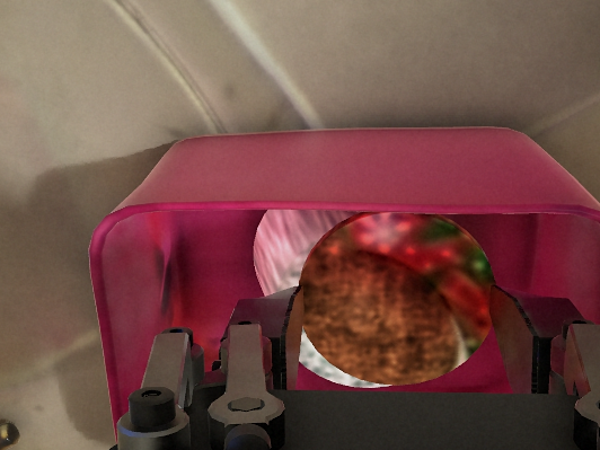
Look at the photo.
Compute the depth of the surface at x=252, y=93 in camera coordinates. approximately 250 millimetres
Need depth of the round patterned disc at x=360, y=317 from the camera. approximately 234 millimetres
what depth is the surface at x=256, y=134 at approximately 251 millimetres
ok so the surface at x=20, y=197 and the surface at x=128, y=300, which one is further away from the camera in this shot the surface at x=20, y=197
Compare the surface at x=167, y=393 with the surface at x=441, y=167: which one is closer to the camera? the surface at x=167, y=393
How long would a straight line from the surface at x=252, y=93 to the round patterned disc at x=360, y=317 be? approximately 71 millimetres
